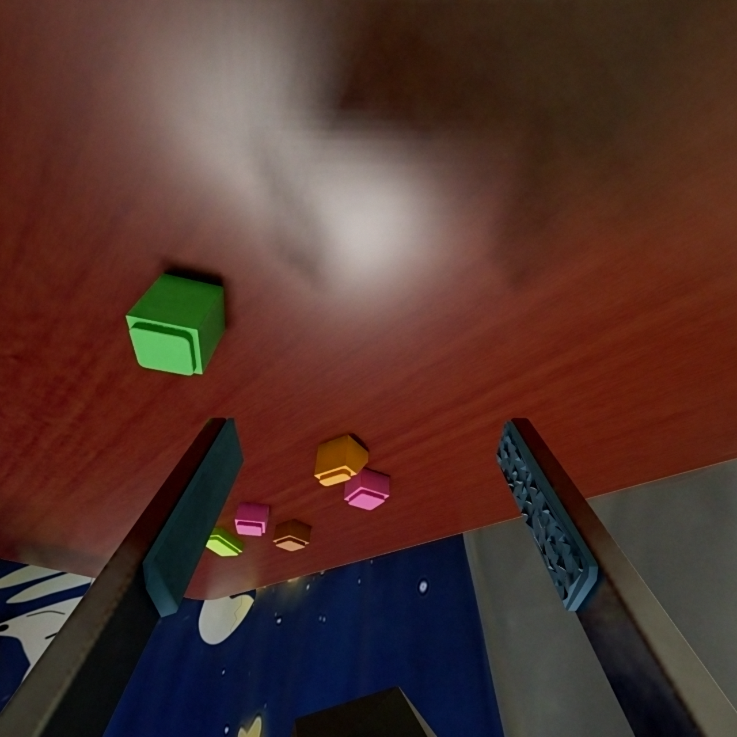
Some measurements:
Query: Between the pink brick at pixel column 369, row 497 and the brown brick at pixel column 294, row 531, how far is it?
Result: 14.8 centimeters
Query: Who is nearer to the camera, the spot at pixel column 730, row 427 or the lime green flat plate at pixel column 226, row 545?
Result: the spot at pixel column 730, row 427
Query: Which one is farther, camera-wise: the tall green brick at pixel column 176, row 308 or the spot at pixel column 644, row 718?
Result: the tall green brick at pixel column 176, row 308
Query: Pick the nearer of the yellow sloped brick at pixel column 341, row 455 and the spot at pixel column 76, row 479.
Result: the yellow sloped brick at pixel column 341, row 455
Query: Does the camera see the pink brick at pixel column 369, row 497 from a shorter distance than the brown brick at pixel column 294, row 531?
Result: yes
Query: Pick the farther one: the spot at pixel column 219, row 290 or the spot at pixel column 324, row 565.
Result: the spot at pixel column 324, row 565
